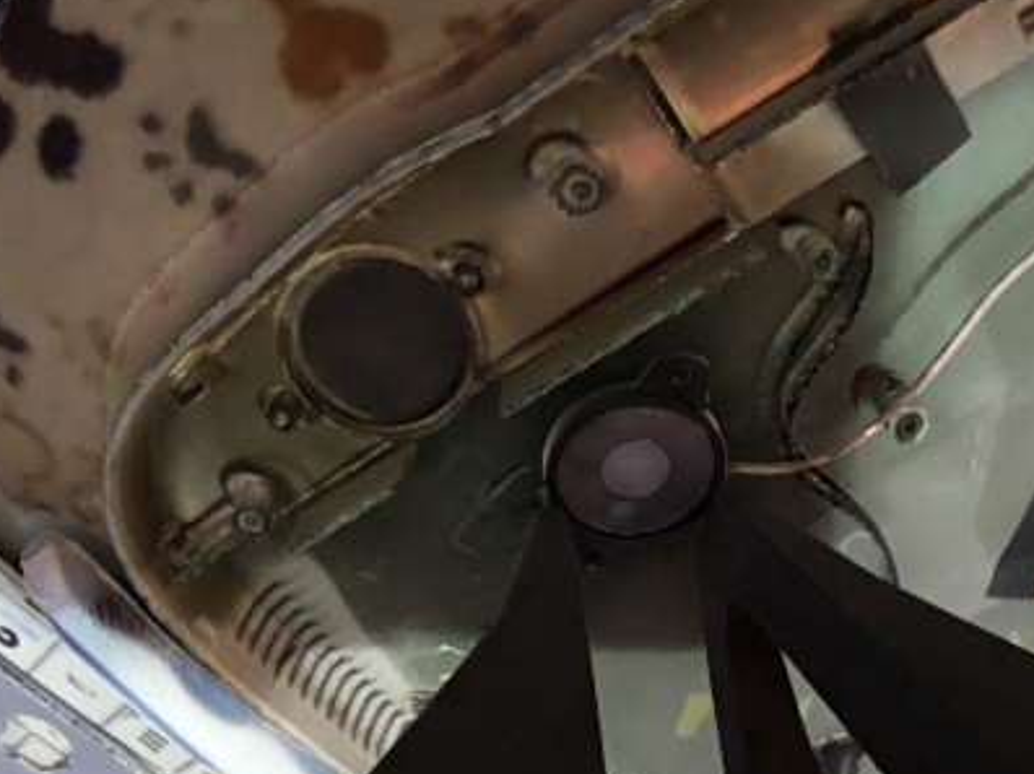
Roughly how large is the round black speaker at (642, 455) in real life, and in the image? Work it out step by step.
Physical size ≈ 2.2 cm
Opposite edges: (549, 501), (714, 421)
Size in pixels = sqrt((714 - 549)^2 + (501 - 421)^2) = 183 px
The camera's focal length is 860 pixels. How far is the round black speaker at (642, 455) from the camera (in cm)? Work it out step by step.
Depth = focal length * physical size / size in pixels = 860 * 2.2 / 183 = 10.3 cm
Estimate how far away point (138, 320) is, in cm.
10.9
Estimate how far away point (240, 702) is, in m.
0.144
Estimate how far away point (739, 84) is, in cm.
7.5
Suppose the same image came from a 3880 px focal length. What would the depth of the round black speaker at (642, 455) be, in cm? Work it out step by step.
Depth = focal length * physical size / size in pixels = 3880 * 2.2 / 183 = 46.6 cm
